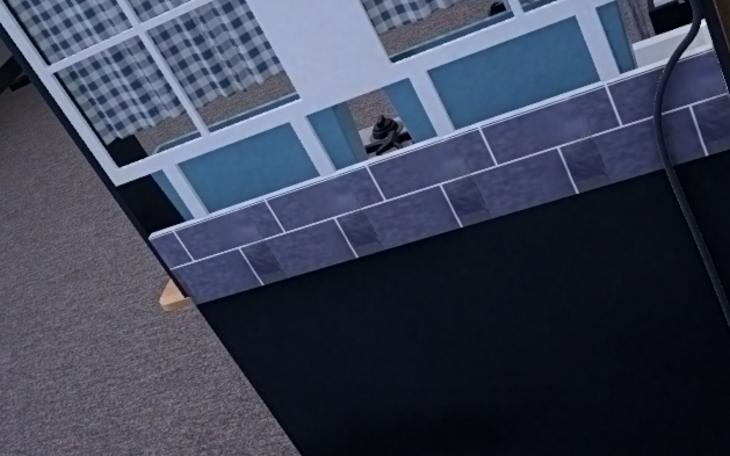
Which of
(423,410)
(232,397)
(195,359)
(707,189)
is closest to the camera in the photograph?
(707,189)

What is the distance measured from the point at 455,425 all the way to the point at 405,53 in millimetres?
501

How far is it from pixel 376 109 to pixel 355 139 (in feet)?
5.64

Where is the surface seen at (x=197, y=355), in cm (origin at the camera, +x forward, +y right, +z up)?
(215.0, -36.6, -28.0)

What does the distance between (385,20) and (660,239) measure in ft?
1.21

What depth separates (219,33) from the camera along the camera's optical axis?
1019mm

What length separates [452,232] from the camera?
3.608ft

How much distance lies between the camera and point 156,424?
6.585ft

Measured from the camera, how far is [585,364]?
1.18 meters

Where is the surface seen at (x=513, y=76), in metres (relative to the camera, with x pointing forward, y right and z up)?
(0.978, 0.144, 0.147)

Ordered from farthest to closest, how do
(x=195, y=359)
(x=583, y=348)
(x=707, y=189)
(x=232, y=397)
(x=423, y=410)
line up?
(x=195, y=359), (x=232, y=397), (x=423, y=410), (x=583, y=348), (x=707, y=189)

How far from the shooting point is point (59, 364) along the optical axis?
2.42 m

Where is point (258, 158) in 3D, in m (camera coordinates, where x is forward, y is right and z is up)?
(1.083, -0.117, 0.076)

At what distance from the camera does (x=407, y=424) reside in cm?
129.0

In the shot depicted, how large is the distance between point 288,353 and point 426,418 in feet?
0.65

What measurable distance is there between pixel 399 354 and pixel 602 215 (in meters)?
0.31

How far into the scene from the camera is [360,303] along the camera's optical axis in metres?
1.18

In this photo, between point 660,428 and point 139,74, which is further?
point 660,428

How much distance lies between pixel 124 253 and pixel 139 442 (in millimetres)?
912

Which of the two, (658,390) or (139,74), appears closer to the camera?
(139,74)

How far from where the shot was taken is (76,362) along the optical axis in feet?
7.83

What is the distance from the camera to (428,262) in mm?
1129

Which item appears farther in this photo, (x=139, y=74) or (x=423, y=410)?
(x=423, y=410)
